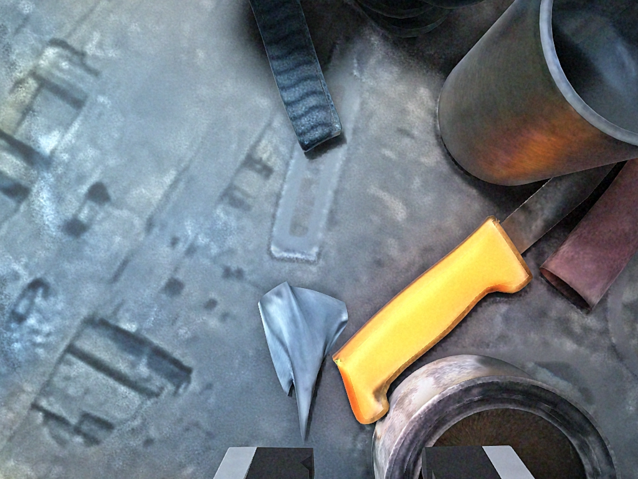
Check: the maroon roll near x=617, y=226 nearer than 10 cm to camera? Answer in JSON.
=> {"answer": false}
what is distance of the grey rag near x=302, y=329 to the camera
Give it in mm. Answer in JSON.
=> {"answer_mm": 244}
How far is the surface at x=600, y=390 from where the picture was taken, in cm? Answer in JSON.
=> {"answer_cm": 26.6}
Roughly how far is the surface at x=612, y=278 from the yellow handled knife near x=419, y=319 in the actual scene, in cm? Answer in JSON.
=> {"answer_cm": 10.4}
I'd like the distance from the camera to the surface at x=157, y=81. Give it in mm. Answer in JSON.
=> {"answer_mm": 254}
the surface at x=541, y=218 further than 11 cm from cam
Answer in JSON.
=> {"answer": true}
